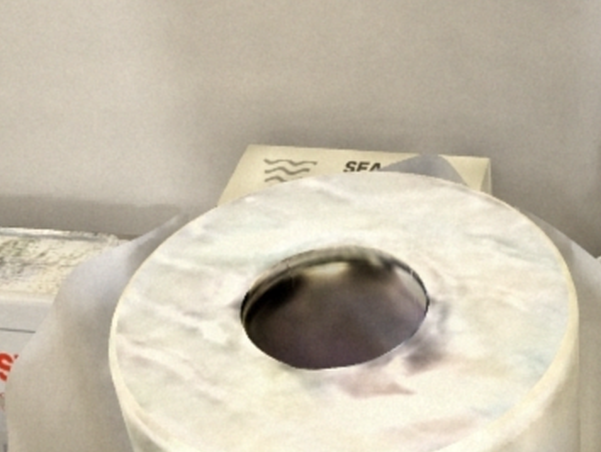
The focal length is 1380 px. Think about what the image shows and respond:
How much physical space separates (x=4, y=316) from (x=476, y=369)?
329mm

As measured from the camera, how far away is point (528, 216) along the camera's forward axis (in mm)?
329

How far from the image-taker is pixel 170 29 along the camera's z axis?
57.0 centimetres

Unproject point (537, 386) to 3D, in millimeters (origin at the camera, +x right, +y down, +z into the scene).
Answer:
(48, 33, 280)

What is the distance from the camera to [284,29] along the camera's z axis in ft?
1.821

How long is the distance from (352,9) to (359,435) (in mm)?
294

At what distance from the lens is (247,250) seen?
0.328 m

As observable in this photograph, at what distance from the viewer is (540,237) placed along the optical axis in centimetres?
31.8

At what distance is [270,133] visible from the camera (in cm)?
58.9

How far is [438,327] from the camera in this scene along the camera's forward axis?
0.298m

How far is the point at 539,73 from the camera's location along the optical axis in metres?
0.537

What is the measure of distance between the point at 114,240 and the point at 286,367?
31.1 cm

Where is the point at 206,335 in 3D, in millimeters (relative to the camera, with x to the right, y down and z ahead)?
(-21, 24, 305)

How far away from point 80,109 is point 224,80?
72 millimetres

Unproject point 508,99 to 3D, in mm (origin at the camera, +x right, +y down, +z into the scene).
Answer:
(83, -50, 547)

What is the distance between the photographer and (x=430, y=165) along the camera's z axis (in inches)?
13.96
